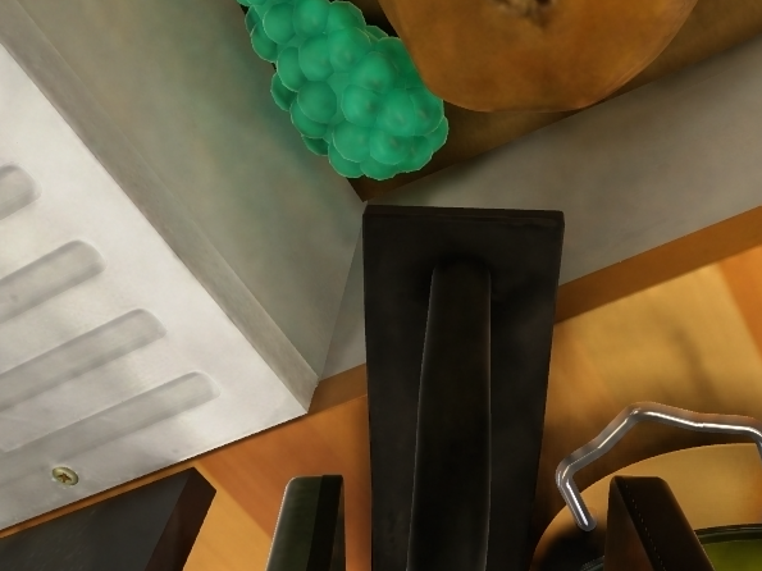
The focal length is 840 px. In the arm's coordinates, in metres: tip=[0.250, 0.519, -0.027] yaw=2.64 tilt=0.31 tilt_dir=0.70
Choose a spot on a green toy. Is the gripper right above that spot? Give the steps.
Green toy: at (332, 88)
Spot straight below the gripper: (478, 468)
Offset right in the picture ≈ -0.043 m
Offset up in the picture ≈ 0.013 m
Picture right, in the arm's axes = (cos(yaw), sin(yaw)) = (cos(2.64), sin(2.64)) = (-0.877, 0.481)
Picture up, in the arm's axes = (-sin(yaw), cos(yaw)) = (-0.481, -0.877)
Move = offset right × picture right + offset up × picture up = -0.043 × (-0.877, 0.481) + 0.013 × (-0.481, -0.877) = (0.031, -0.032) m
Goal = tip + move = (0.250, 0.519) + (0.031, -0.032) = (0.281, 0.487) m
Length of the move = √(0.031² + (-0.032)²) = 0.045 m
Lined up (within 0.02 m)? 0.045 ≥ 0.02, so no
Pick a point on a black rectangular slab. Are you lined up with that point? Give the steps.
Black rectangular slab: at (429, 345)
Spot straight below the gripper: (478, 468)
Offset right in the picture ≈ -0.009 m
Offset up in the picture ≈ 0.013 m
Picture right, in the arm's axes = (cos(yaw), sin(yaw)) = (cos(2.64), sin(2.64)) = (-0.877, 0.481)
Picture up, in the arm's axes = (-sin(yaw), cos(yaw)) = (-0.481, -0.877)
Move = offset right × picture right + offset up × picture up = -0.009 × (-0.877, 0.481) + 0.013 × (-0.481, -0.877) = (0.002, -0.016) m
Goal = tip + move = (0.250, 0.519) + (0.002, -0.016) = (0.252, 0.503) m
Length of the move = √(0.002² + (-0.016)²) = 0.016 m
Lined up (within 0.02 m)? 0.016 < 0.02, so yes
